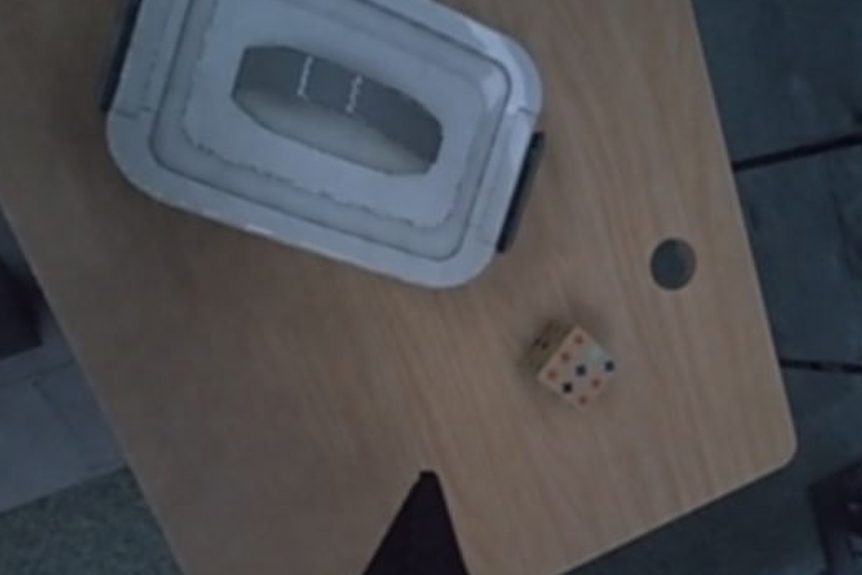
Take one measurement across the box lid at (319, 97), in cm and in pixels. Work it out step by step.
Physical size ~ 23.9 cm
Edge pixels: (132, 35), (521, 165)
Apparent size = sqrt((521 - 132)**2 + (165 - 35)**2) = 410 px
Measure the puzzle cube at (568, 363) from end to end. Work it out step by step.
Physical size ~ 7.4 cm
Edge pixels: (537, 338), (602, 389)
Apparent size = sqrt((602 - 537)**2 + (389 - 338)**2) = 83 px
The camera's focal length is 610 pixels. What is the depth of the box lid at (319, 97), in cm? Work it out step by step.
Depth = focal length * physical size / apparent size = 610 * 23.9 / 410 = 35.6 cm
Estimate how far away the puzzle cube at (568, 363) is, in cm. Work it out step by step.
Depth = focal length * physical size / apparent size = 610 * 7.4 / 83 = 54.4 cm
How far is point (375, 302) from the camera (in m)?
0.526
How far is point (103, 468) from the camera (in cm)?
82.4
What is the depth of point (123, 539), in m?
1.070
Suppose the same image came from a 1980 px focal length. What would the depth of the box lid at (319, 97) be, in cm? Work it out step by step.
Depth = focal length * physical size / apparent size = 1980 * 23.9 / 410 = 115.4 cm
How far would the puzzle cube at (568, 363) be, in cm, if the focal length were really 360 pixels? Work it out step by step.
Depth = focal length * physical size / apparent size = 360 * 7.4 / 83 = 32.1 cm
